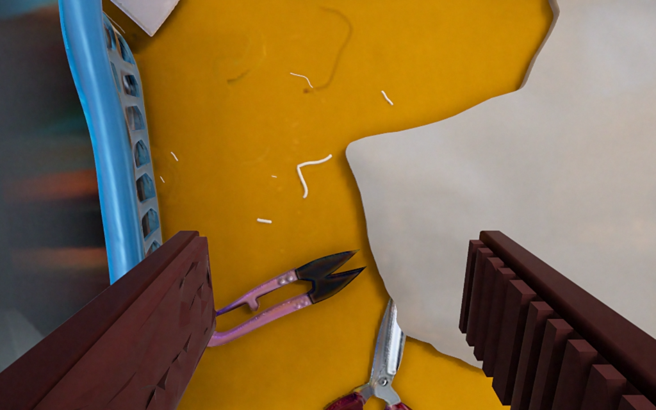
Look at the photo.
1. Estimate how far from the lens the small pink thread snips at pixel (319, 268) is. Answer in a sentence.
The scene depth at the small pink thread snips at pixel (319, 268) is 22.2 cm.
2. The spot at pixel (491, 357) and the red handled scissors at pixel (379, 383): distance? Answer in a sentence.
distance from the spot at pixel (491, 357) to the red handled scissors at pixel (379, 383) is roughly 18.8 cm
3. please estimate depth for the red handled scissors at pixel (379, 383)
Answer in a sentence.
Relative to the camera, the red handled scissors at pixel (379, 383) sit at a depth of 22.8 cm.
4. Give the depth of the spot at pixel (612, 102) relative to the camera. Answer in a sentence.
The camera is separated from the spot at pixel (612, 102) by 21.1 cm.
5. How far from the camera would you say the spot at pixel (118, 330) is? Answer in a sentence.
The estimated depth of the spot at pixel (118, 330) from the camera is 4.2 cm.
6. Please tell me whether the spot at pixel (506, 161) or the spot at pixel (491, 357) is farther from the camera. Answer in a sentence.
Checking the spot at pixel (506, 161) against the spot at pixel (491, 357), the farther from the camera turns out to be the spot at pixel (506, 161).
